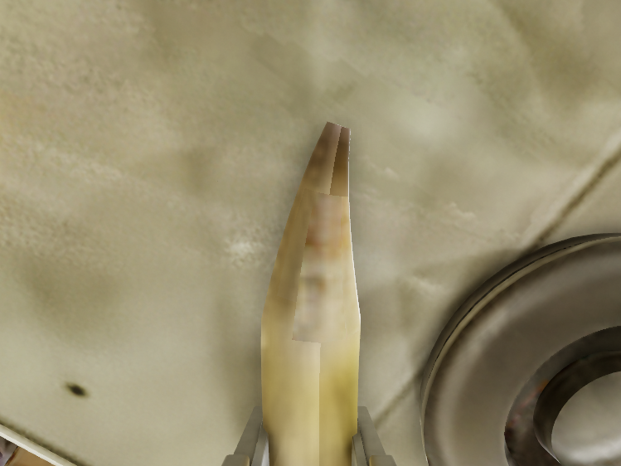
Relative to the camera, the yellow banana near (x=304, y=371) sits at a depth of 15.3 cm.
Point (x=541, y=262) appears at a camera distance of 17.2 cm.
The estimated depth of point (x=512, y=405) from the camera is 18.7 cm.
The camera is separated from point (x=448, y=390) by 18.0 cm.
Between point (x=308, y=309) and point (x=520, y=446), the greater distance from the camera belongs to point (x=520, y=446).
